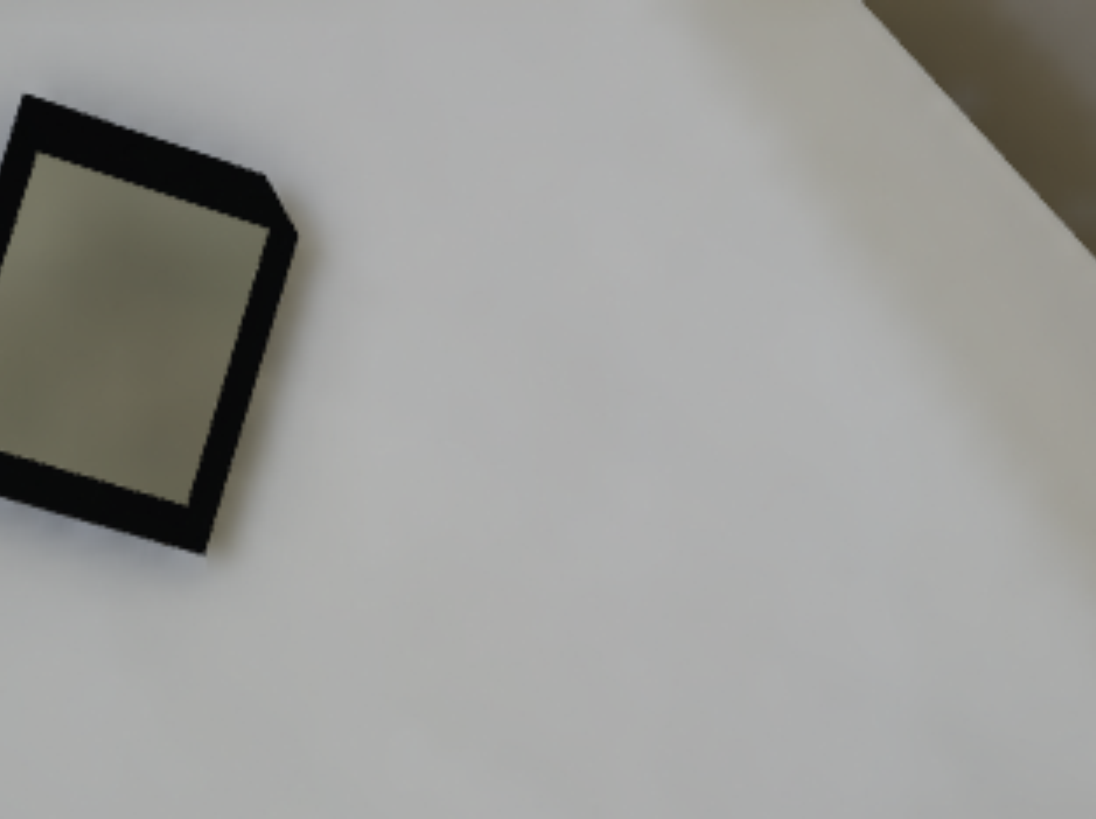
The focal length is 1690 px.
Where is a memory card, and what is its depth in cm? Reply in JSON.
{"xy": [183, 299], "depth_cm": 13.8}
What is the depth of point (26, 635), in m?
0.14
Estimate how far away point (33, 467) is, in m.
0.14
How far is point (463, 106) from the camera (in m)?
0.15
